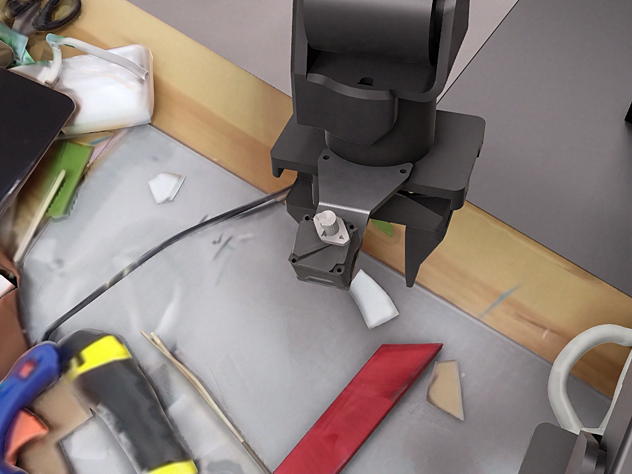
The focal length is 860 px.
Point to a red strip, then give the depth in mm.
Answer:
(347, 411), 589 mm

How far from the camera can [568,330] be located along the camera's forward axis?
24.08 inches

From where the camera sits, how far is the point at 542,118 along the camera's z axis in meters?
1.20

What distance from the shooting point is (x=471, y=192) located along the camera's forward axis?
115.9 cm

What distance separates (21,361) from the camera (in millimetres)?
614

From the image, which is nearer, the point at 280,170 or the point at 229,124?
the point at 280,170

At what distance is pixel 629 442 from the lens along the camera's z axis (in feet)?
1.00

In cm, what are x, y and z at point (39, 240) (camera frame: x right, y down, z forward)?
(-22.1, 0.3, 68.3)

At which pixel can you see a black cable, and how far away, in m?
(57,323), 0.649 m

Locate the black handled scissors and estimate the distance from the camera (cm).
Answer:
[31,23], 76.8 cm

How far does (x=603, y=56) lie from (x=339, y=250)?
98.2 cm

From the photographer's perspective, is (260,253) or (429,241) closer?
(429,241)

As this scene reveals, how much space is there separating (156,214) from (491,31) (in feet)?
3.50

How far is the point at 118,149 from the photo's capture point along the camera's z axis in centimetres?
71.2

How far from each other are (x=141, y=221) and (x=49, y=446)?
18.4 cm

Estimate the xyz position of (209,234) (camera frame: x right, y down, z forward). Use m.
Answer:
(-0.083, -0.002, 0.670)

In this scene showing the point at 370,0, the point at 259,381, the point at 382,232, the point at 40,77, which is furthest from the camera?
the point at 40,77

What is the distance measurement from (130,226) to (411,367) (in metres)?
0.25

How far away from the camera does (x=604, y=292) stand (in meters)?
0.62

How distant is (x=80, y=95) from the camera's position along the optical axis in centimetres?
70.0
